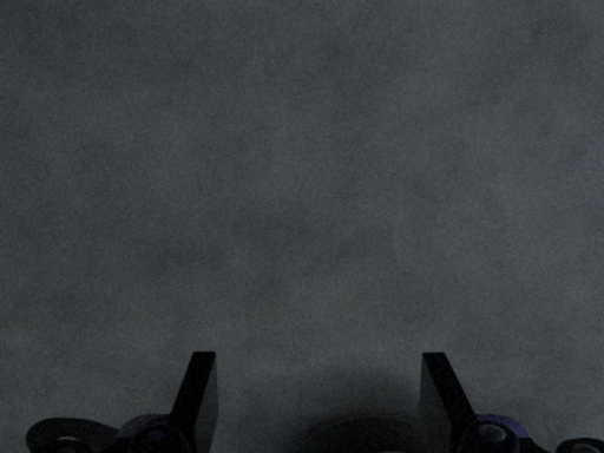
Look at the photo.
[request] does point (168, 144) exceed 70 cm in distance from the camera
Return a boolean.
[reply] false
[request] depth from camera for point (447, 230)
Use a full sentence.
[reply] The distance from the camera to point (447, 230) is 43.5 cm.
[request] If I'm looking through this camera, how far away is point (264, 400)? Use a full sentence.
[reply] Relative to the camera, point (264, 400) sits at a depth of 44.1 cm.
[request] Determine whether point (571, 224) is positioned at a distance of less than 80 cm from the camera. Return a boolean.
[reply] true
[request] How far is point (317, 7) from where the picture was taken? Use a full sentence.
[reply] From the viewpoint of this photo, point (317, 7) is 41.9 cm away.
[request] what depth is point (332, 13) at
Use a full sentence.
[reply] Point (332, 13) appears at a camera distance of 42.0 cm.
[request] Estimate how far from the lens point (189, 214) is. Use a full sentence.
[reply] Relative to the camera, point (189, 214) sits at a depth of 42.8 cm.
